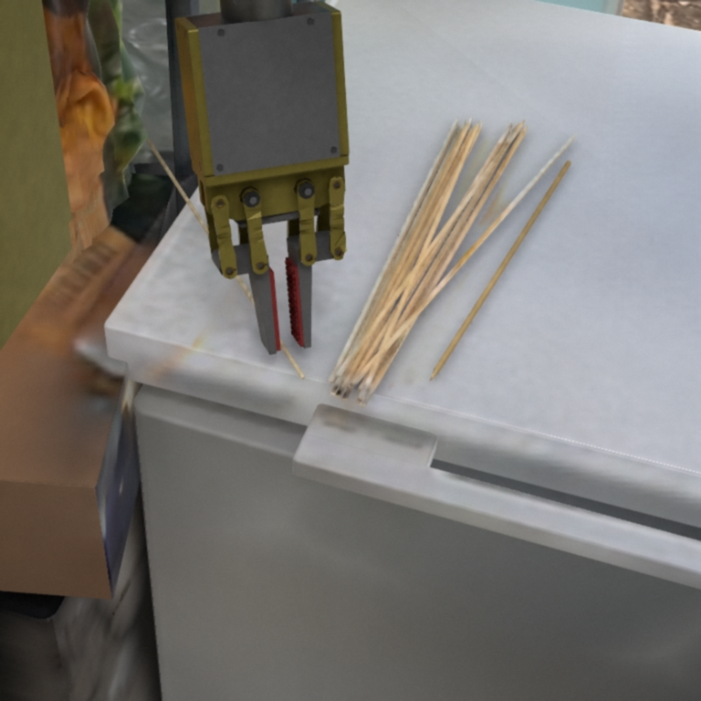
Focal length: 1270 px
Quick check: how far is the spot at pixel [211, 57] from the spot at pixel [283, 37] in centimeters? Answer: The spot at pixel [211, 57] and the spot at pixel [283, 37] sit about 4.4 centimeters from each other.
Quick check: how far is the spot at pixel [70, 228] from the bare bamboo skewer at [459, 333] in centimeters? Answer: The spot at pixel [70, 228] and the bare bamboo skewer at [459, 333] sit about 30.0 centimeters from each other.
Quick check: how far is the spot at pixel [308, 171] from the spot at pixel [65, 217] in centimeters? Answer: The spot at pixel [308, 171] and the spot at pixel [65, 217] sit about 40.8 centimeters from each other.
Quick check: how far is the spot at pixel [501, 156] from the spot at pixel [210, 87] in centimeters? Answer: The spot at pixel [501, 156] and the spot at pixel [210, 87] sit about 34.3 centimeters from each other.
The spot at pixel [70, 228] is how far from the camera in centimeters? Answer: In camera coordinates, the spot at pixel [70, 228] has a depth of 93.5 centimeters.
Give the depth of the spot at pixel [211, 57] relative to the camera. Use centimeters. Answer: Measured from the camera, the spot at pixel [211, 57] is 72.6 centimeters away.
please estimate depth for the bare bamboo skewer at [459, 333]
Use centimeters. Answer: The bare bamboo skewer at [459, 333] sits 86.1 centimeters from the camera.
Quick one: depth of the spot at pixel [65, 217] in centimeters? Answer: The spot at pixel [65, 217] has a depth from the camera of 38.6 centimeters.
